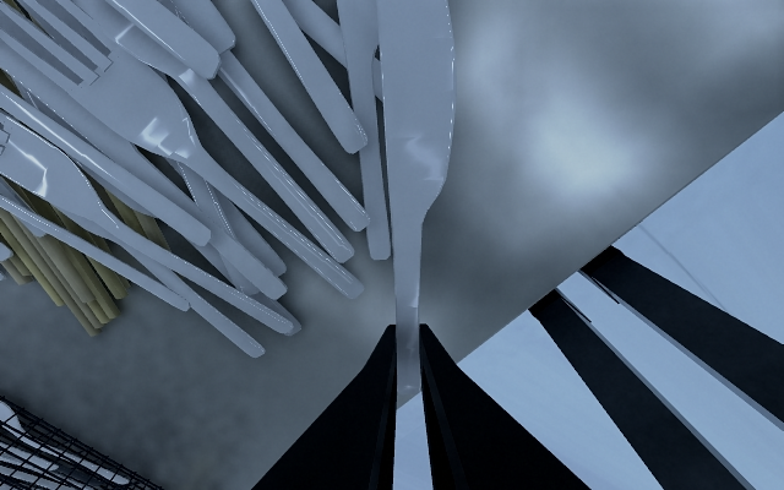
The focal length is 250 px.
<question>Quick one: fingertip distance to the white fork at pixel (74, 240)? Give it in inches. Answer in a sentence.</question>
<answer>From the end effector fingertips to the white fork at pixel (74, 240) it is 6.0 in.</answer>
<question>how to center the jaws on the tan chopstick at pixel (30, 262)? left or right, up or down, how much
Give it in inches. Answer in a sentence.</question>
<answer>To center the tan chopstick at pixel (30, 262) on the tool axis, the gripper moves 7.7 in left and 0.6 in up.</answer>
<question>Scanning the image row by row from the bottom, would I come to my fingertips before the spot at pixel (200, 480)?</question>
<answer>No.</answer>
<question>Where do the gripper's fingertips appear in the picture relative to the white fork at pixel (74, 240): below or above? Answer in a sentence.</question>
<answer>The gripper's fingertips appear below the white fork at pixel (74, 240) in the picture.</answer>
